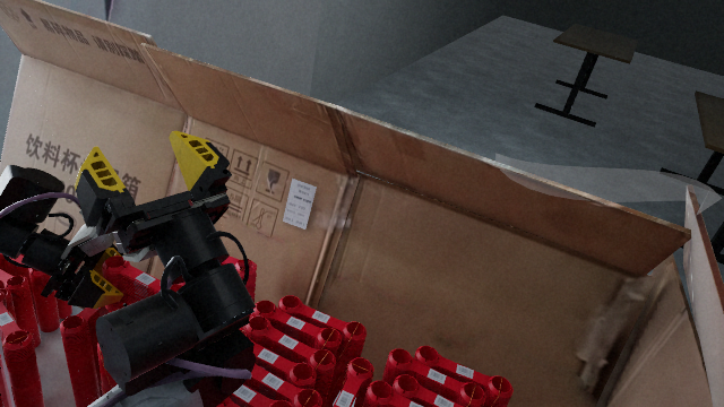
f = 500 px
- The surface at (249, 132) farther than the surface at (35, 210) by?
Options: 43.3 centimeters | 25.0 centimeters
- 25.0 centimeters
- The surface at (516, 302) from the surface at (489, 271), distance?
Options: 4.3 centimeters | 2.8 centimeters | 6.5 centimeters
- 6.5 centimeters
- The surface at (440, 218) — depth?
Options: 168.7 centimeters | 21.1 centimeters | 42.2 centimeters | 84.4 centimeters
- 84.4 centimeters
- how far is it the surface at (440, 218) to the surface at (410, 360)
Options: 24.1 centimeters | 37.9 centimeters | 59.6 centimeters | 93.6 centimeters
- 24.1 centimeters
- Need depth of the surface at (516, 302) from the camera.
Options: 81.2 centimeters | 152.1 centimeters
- 81.2 centimeters
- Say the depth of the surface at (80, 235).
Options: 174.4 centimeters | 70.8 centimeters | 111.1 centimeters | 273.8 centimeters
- 70.8 centimeters
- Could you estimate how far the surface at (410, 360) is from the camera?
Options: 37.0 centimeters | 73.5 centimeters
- 73.5 centimeters
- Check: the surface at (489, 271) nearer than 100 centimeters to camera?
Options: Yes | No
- Yes
